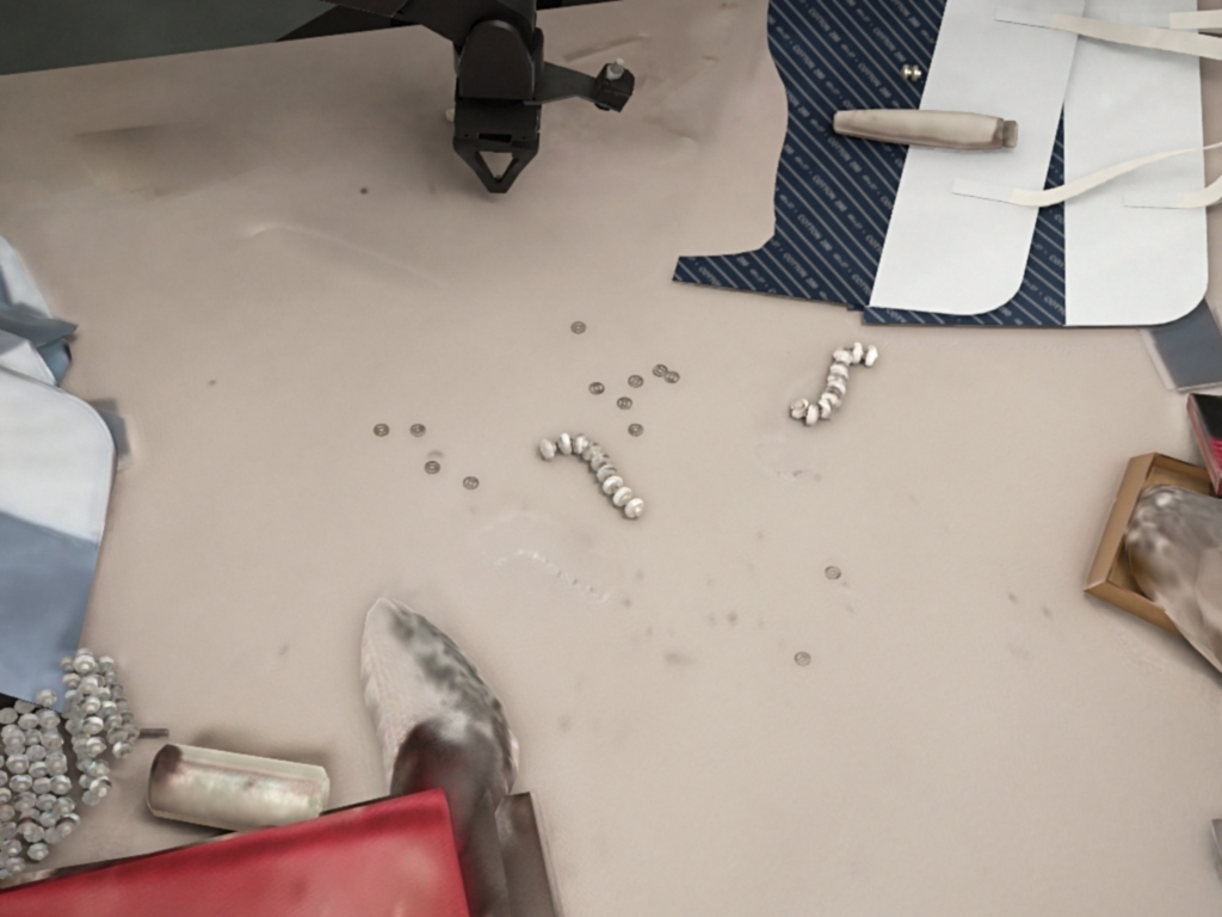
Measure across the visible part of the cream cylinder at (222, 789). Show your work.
Physical size ≈ 12.6 cm
Edges: (148, 778), (326, 806)
Size in pixels = √((326 − 148)² + (806 − 778)²) = 180 px
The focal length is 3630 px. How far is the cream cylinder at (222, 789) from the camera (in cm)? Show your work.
Distance = focal length × physical size ÷ size in pixels = 3630 × 12.6 ÷ 180 = 254.1 cm
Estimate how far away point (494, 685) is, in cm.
263.6
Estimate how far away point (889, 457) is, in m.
2.78
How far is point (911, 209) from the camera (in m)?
2.93
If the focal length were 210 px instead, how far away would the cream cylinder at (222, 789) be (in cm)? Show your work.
Distance = focal length × physical size ÷ size in pixels = 210 × 12.6 ÷ 180 = 14.7 cm
